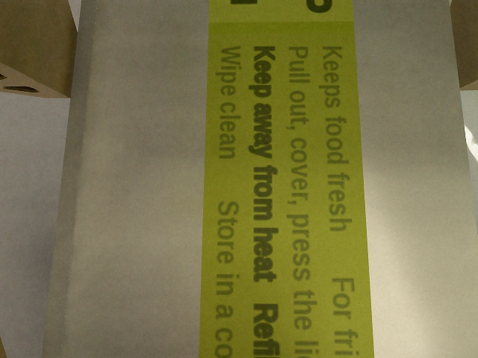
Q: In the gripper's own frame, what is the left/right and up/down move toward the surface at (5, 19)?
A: You'd go 1.6 inches left and 1.9 inches up.
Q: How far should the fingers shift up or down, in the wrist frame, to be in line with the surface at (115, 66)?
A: The surface at (115, 66) is 1.4 inches up.
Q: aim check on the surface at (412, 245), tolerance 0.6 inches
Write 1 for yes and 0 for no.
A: 0
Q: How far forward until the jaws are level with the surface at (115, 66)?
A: About 1.4 inches along the axis.
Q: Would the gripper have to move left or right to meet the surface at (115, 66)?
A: I'm going with left.
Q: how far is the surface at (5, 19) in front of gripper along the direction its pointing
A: 0.9 inches.
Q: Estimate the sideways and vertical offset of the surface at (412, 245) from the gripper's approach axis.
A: You'd move 1.1 inches right and 0.6 inches up.
